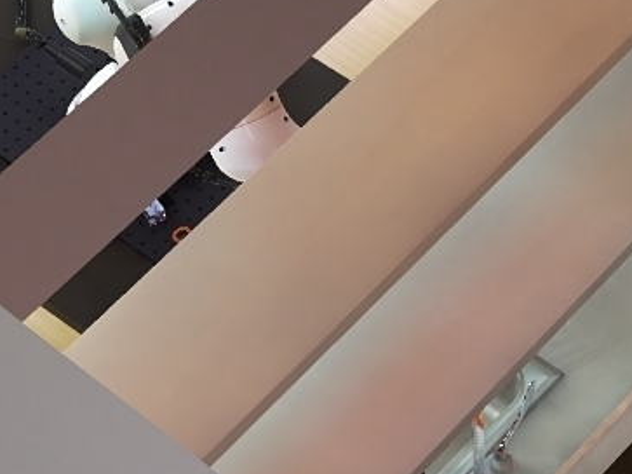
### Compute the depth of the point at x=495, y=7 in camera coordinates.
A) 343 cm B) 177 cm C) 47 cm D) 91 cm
A

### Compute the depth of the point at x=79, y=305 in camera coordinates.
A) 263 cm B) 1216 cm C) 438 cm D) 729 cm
C

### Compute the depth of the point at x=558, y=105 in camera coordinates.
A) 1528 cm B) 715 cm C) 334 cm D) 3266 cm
C

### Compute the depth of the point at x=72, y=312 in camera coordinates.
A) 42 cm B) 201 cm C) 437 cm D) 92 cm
C

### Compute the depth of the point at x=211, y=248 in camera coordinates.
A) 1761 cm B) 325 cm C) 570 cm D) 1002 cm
B

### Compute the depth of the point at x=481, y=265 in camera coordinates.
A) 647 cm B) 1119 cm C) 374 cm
C

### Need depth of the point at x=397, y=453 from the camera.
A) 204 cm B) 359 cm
B

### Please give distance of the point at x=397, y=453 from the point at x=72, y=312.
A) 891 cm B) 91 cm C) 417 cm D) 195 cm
B

